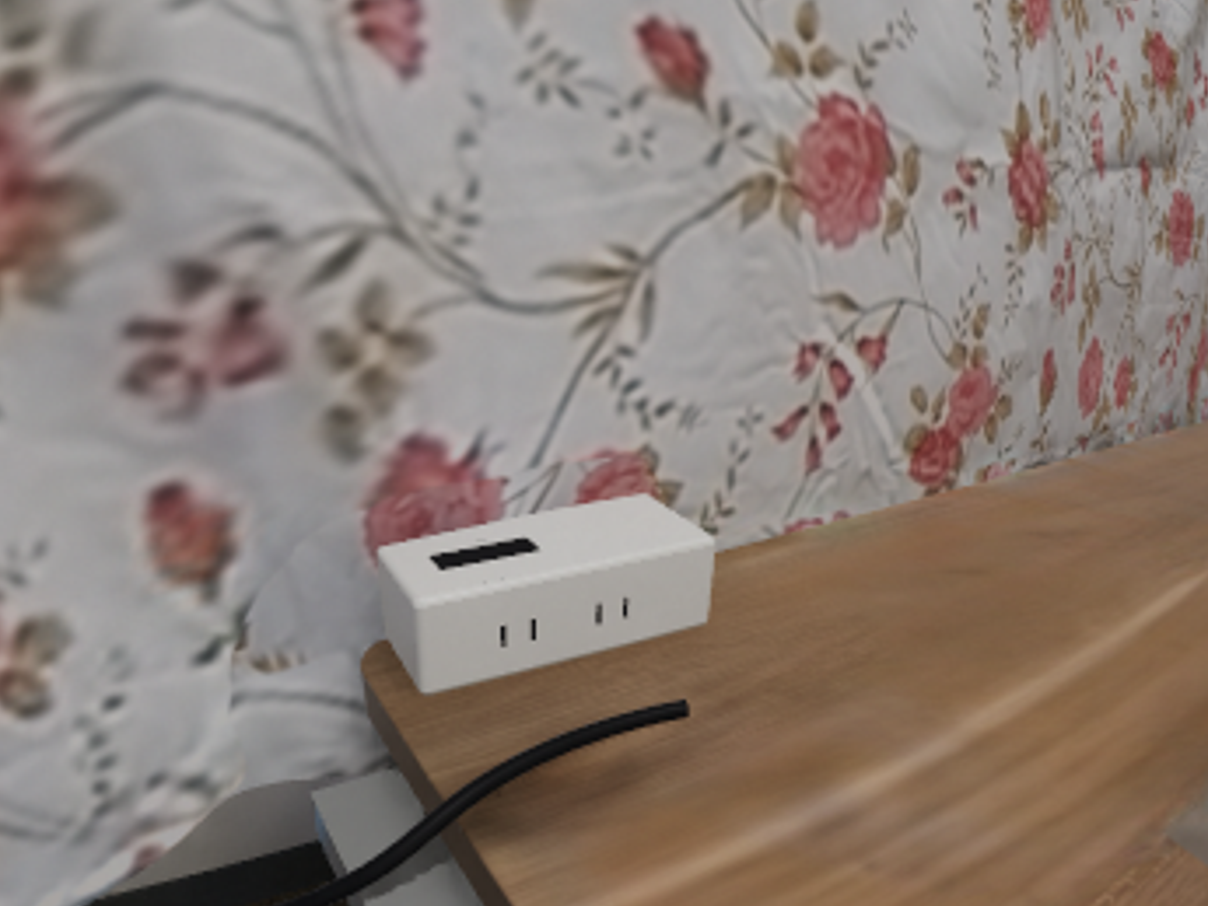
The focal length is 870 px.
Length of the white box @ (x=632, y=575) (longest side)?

approximately 134 mm

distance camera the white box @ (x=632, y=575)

approximately 331 mm

